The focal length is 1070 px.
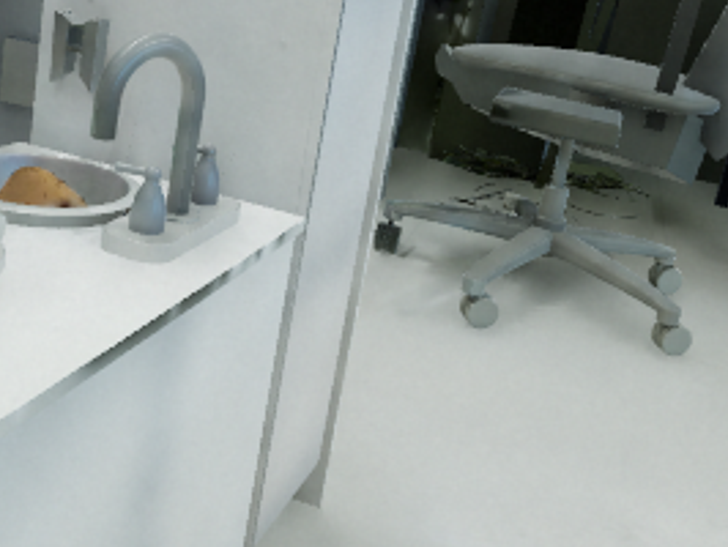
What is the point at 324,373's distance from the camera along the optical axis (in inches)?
49.25

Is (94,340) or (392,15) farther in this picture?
(392,15)

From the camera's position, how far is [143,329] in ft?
2.33

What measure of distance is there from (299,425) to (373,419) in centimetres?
42.5

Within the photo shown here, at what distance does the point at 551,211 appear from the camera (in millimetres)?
2229

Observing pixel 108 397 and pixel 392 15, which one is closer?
pixel 108 397

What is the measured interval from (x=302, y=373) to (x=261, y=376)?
0.517ft

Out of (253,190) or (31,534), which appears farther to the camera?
(253,190)

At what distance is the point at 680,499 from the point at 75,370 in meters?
1.15

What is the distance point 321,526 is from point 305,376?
25.7cm

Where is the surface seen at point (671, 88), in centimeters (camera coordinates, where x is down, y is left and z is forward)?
(-39.4, -65.8, 225.5)

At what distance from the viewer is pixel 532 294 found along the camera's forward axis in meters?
2.28

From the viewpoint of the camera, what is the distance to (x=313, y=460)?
1314mm

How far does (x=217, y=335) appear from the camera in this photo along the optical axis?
864mm

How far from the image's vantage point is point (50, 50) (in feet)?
3.31

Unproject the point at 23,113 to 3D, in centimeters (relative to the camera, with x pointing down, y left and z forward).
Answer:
(-19.4, 41.3, 130.0)

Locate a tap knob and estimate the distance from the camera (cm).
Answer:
[151, 214], 81.6 cm

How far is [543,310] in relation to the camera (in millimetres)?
2195

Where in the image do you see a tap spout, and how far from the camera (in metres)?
[182, 154], 0.850 metres
